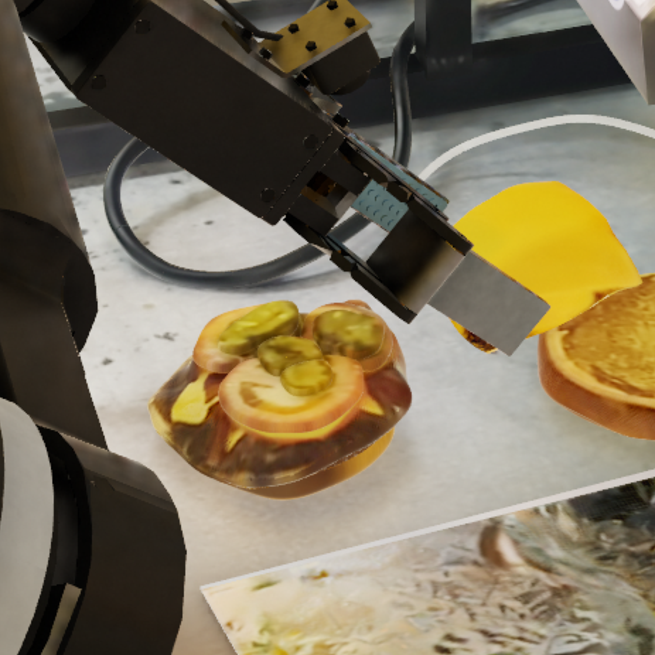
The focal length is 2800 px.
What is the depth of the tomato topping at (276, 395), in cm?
128.3
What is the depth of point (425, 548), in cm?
124.8
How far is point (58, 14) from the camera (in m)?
0.921
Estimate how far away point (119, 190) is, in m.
1.499
